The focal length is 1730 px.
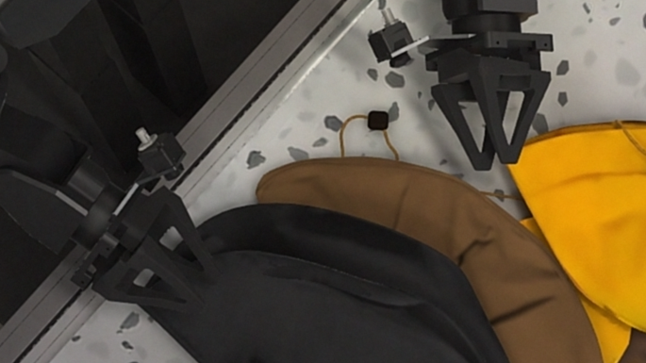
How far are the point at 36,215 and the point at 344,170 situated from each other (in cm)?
30.3

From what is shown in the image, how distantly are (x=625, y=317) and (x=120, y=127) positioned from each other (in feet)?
2.295

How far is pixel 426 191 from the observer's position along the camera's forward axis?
4.987 ft

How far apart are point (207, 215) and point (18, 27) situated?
18.34 inches

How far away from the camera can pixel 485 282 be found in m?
1.484

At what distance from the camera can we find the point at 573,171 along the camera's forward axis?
4.890 feet

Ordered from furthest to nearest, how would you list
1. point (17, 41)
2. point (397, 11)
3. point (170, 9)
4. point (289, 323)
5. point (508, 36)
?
point (170, 9) > point (397, 11) > point (289, 323) > point (508, 36) > point (17, 41)

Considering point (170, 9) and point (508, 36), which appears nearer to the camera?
point (508, 36)

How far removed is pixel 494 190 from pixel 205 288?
27.6cm

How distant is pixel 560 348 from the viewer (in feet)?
4.805

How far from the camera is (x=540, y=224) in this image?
148.6cm

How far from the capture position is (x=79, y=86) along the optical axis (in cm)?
172.0

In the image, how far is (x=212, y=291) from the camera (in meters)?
1.502

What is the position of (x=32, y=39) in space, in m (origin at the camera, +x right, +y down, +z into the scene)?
(-0.196, -0.096, 1.159)

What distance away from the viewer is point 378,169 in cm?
154.0

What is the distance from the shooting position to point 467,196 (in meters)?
1.506

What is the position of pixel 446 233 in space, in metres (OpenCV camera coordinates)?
(0.107, 0.045, 1.504)

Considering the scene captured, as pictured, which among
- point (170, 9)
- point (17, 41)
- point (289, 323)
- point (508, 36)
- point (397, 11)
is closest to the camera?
point (17, 41)

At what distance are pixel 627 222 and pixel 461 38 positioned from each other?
21.8 cm

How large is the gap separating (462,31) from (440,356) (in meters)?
0.272

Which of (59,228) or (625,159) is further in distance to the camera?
(625,159)

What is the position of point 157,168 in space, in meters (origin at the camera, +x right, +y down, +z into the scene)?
(-0.129, -0.010, 1.351)

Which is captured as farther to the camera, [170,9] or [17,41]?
[170,9]
